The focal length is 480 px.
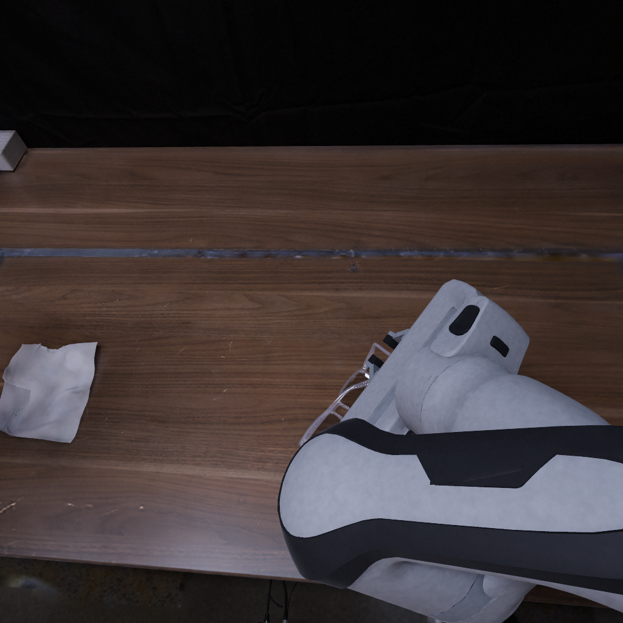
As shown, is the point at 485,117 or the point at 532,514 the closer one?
the point at 532,514

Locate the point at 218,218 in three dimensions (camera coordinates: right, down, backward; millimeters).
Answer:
(-164, -165, -848)

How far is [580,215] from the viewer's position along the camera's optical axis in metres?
0.79

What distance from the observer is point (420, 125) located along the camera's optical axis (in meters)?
0.90

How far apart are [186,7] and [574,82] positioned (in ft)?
2.14

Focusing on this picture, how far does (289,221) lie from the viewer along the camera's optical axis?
0.83 m

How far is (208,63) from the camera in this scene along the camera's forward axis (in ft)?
2.63

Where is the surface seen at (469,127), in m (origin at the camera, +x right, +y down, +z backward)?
(0.298, -0.346, -0.899)

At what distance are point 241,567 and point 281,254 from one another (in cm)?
46.1

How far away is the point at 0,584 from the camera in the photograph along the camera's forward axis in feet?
4.45

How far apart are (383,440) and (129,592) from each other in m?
1.37

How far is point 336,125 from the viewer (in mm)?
907

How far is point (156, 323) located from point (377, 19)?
58.3 centimetres

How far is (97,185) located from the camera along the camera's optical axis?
35.96 inches

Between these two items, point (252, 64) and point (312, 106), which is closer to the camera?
point (252, 64)

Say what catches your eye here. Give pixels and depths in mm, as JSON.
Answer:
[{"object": "white tissue", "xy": [58, 389], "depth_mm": 693}]

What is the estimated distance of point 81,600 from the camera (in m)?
1.32

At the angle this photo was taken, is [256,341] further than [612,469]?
Yes
